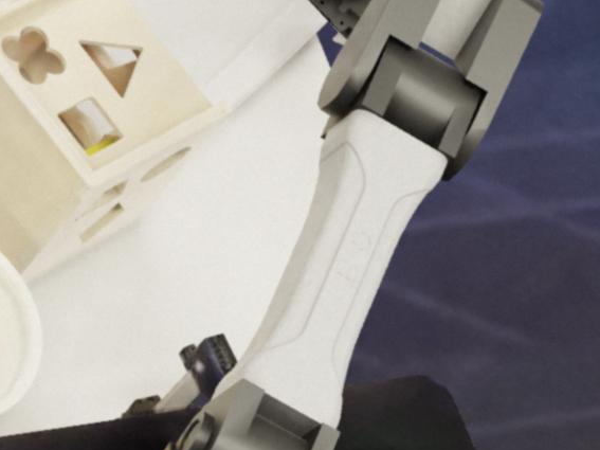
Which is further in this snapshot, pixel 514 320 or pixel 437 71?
pixel 514 320

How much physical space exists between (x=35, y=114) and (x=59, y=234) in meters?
0.090

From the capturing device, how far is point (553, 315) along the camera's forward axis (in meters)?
4.014

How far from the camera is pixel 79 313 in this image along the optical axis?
273.8 centimetres

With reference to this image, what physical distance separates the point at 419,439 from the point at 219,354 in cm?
18.0

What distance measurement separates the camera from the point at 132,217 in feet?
9.130

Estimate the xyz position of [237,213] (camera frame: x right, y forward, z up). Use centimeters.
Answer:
(-4.4, 285.3, 0.8)

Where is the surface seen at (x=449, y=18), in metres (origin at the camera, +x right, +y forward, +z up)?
(0.091, 2.487, 0.126)

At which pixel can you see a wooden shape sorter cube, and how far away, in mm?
[23,197], 2655 mm

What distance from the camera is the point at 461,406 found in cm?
389.3

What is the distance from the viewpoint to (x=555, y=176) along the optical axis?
4116 millimetres

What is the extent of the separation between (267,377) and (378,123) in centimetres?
18.0

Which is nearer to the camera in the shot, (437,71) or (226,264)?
(437,71)

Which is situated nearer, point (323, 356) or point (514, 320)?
point (323, 356)

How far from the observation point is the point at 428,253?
3.975 meters

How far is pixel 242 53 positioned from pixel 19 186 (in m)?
0.316

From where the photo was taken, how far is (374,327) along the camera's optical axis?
389.1 cm

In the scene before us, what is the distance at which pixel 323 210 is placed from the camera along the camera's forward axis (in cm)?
240.5
